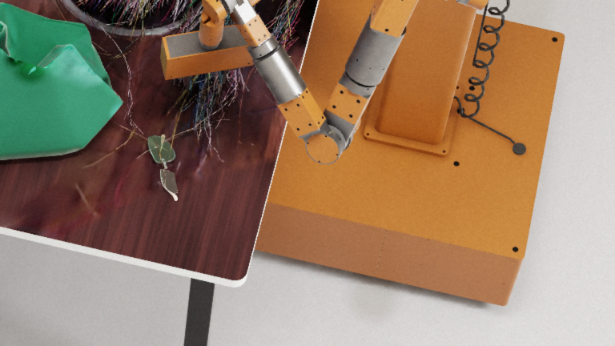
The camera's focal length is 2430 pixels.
Q: Depth to the eyeglasses near (162, 149), please. Answer in a sentence.
A: I'd estimate 4.34 m.
Q: Depth to pixel (391, 274), please. Answer in a sentence.
A: I'd estimate 5.01 m.
Q: Depth to pixel (448, 34), please. Answer in a sentence.
A: I'd estimate 4.61 m.
Q: Depth to pixel (239, 64), please. Answer in a sentence.
A: I'd estimate 4.23 m.
Q: Depth to pixel (209, 310), please. Answer in a sentence.
A: I'd estimate 4.46 m.
Q: Depth to pixel (78, 62), please. Answer in a sentence.
A: I'd estimate 4.15 m.
Q: how far away is pixel (100, 11) from the camera in this shot
Tell me briefly.
A: Estimated at 4.48 m.
